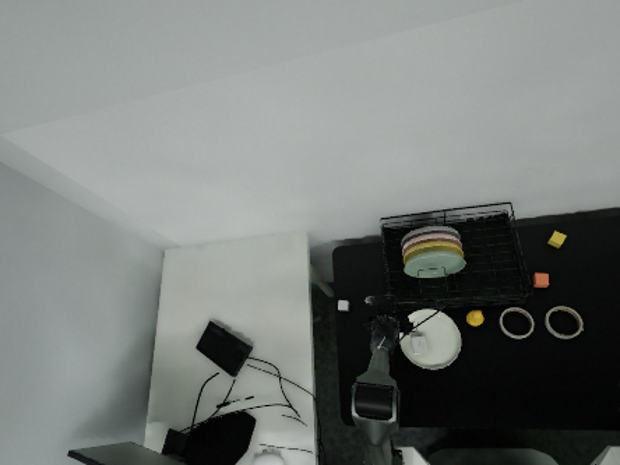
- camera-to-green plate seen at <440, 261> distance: 137 centimetres.
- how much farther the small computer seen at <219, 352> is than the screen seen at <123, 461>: 31 centimetres.
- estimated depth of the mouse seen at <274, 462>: 126 centimetres.
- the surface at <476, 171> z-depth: 118 centimetres.
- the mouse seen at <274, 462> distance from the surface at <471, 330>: 72 centimetres.
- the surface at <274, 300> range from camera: 146 centimetres.
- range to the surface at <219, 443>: 133 centimetres.
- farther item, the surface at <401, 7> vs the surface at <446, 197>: The surface at <446, 197>.
